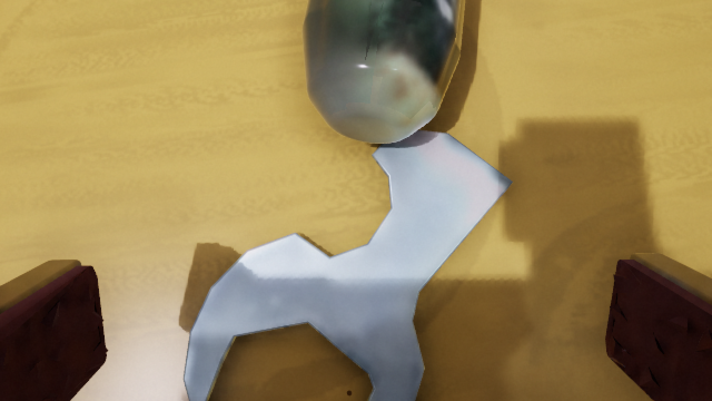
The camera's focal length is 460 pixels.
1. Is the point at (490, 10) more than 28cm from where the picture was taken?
No.
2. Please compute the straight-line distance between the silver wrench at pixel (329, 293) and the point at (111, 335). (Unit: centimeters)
4.8cm.
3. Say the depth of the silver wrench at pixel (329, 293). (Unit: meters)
0.099m.
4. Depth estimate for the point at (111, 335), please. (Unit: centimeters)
10.0cm.
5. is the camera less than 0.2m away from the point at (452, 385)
Yes.
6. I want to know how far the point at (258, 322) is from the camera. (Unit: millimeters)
98mm.
